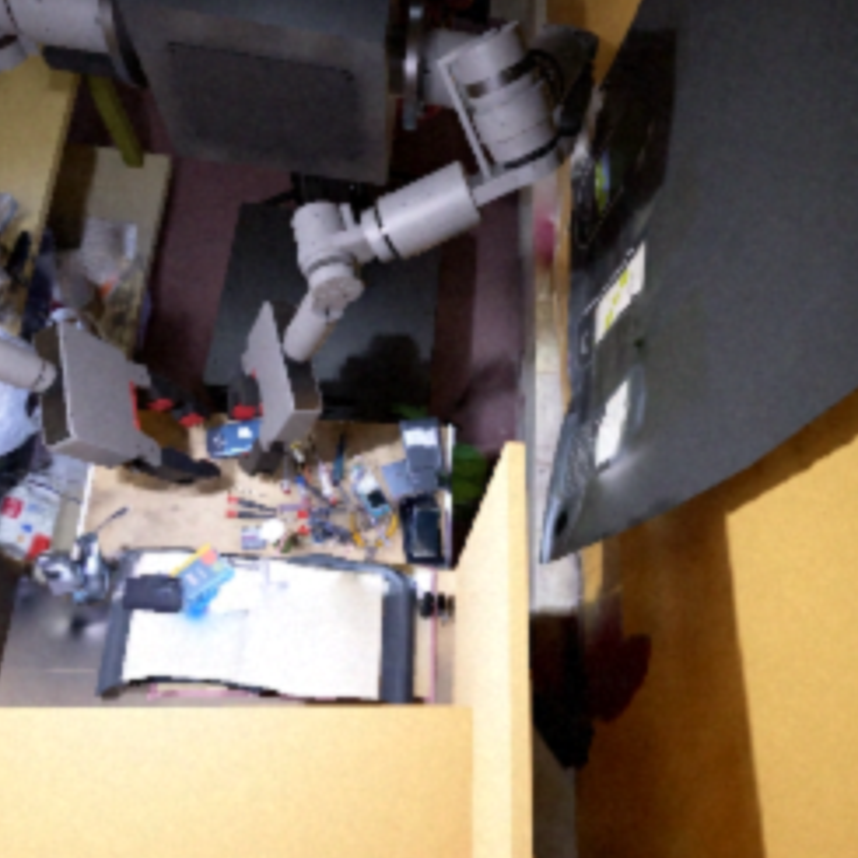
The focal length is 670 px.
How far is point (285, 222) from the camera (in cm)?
170.6
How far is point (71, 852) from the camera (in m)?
0.656
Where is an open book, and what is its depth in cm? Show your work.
Pixel: (355, 611)
Edges: (109, 620), (416, 631)
Apparent size = √((416 − 109)² + (631 − 620)²) = 307 px
Physical size ≈ 42.9 cm
Depth = focal length × physical size / apparent size = 670 × 42.9 / 307 = 93.6 cm
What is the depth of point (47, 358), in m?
0.870
